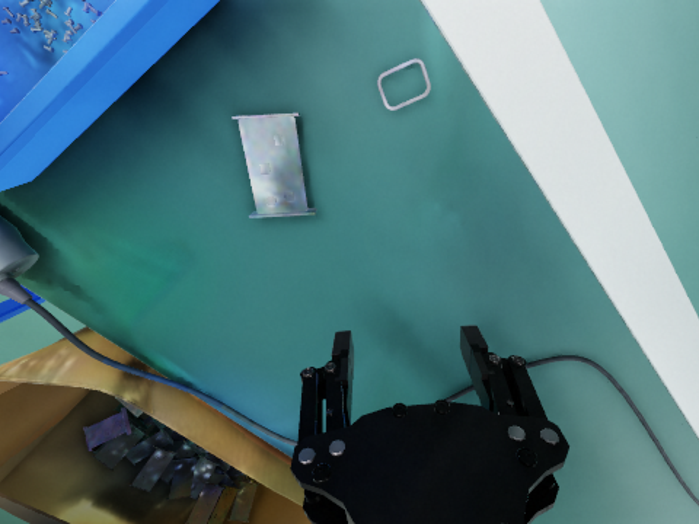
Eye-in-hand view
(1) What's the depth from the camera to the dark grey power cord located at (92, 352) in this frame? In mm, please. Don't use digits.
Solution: Two hundred sixty-nine millimetres
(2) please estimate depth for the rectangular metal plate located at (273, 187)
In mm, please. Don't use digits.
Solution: Two hundred twenty-seven millimetres
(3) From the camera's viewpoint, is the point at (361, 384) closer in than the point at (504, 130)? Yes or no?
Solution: No
